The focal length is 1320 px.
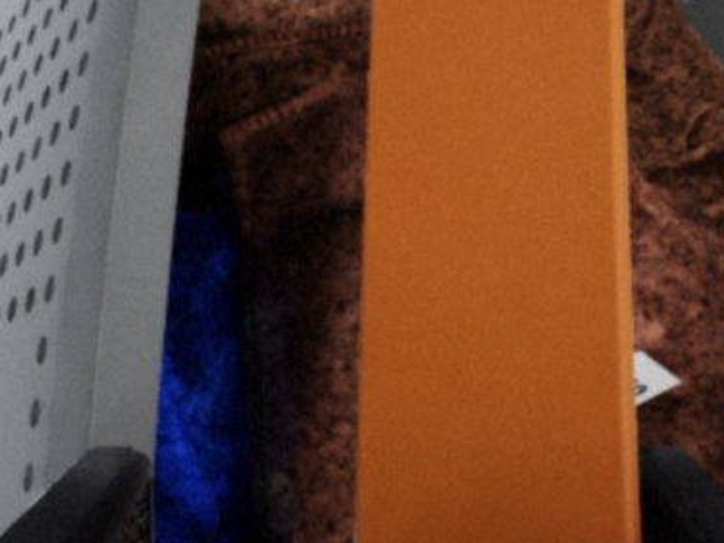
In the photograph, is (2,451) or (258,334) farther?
(258,334)

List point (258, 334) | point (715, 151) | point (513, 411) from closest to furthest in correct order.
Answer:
1. point (513, 411)
2. point (258, 334)
3. point (715, 151)

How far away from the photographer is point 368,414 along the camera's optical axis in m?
0.121

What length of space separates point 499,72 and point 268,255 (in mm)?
171

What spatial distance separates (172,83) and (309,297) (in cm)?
10.7

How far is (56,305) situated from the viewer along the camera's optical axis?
21.6 cm

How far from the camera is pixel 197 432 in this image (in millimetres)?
296

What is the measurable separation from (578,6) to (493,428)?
0.039 metres

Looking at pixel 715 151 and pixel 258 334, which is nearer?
pixel 258 334

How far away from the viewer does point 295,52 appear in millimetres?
324

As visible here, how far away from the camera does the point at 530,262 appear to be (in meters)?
0.115

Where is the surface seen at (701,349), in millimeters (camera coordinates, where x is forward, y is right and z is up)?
(307, 79, -18)

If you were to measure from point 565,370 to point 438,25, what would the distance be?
3.7 cm

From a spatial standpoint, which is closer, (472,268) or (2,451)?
(472,268)

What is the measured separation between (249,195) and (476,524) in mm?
173

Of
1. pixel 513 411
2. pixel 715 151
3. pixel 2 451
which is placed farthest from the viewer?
pixel 715 151

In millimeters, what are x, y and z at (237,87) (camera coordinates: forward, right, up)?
(325, -31, 45)

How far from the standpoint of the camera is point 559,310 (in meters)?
0.112

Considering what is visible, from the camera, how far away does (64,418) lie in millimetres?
178

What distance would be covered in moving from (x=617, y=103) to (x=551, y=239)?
13 millimetres

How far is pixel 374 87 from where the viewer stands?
12.9 cm

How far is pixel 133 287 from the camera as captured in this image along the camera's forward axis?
6.97 inches

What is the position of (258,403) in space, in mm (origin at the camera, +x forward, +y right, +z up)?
(283, -22, -28)
